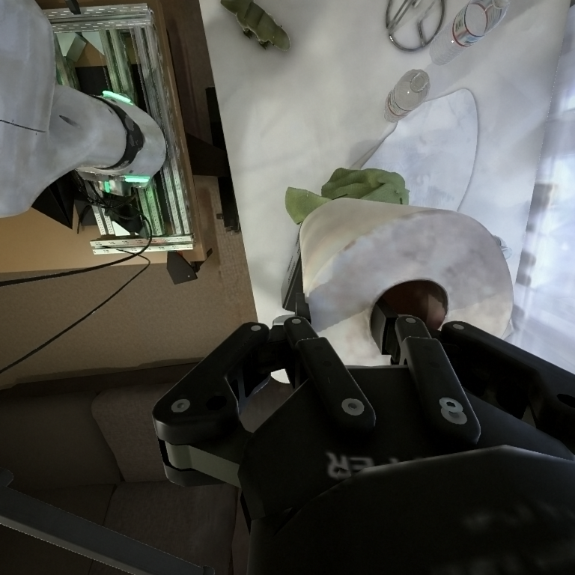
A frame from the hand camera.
How far is the metal paper towel holder at (x=407, y=7) from me, looking through this camera?

19.5 inches

What's the 3D distance the metal paper towel holder at (x=407, y=7) to the water bottle at (x=415, y=96)?

6.7 inches

How far away from the viewer does the green toy at (x=266, y=28) sit?

21.5 inches

What's the range from the camera to the water bottle at (x=415, y=96)?

19.5 inches

